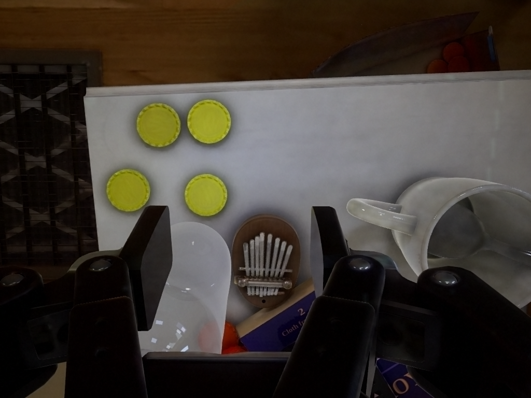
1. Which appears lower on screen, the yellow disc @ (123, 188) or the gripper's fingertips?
In the frame, the gripper's fingertips appear lower than the yellow disc @ (123, 188).
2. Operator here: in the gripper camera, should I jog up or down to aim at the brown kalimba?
It has to go down to point at the brown kalimba.
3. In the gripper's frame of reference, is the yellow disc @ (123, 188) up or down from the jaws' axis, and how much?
For the arm to point straight at the yellow disc @ (123, 188), its up/down shift in gripper coordinates is 0.06 m down.
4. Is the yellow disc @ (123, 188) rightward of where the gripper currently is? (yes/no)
No.
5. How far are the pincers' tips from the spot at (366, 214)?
About 0.17 m.
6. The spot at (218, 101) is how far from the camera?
Looks like 0.38 m.
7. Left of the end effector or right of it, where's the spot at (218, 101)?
Left, as far as I can tell.
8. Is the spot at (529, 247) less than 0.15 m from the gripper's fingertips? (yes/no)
No.
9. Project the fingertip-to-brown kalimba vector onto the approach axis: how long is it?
Roughly 0.18 m.
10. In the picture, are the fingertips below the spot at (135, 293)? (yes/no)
No.
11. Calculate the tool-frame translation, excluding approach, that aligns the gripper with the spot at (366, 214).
The sideways and vertical offset from the gripper's axis to the spot at (366, 214) is 0.07 m right and 0.05 m down.
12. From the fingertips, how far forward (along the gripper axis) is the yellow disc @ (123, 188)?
Looks like 0.21 m.
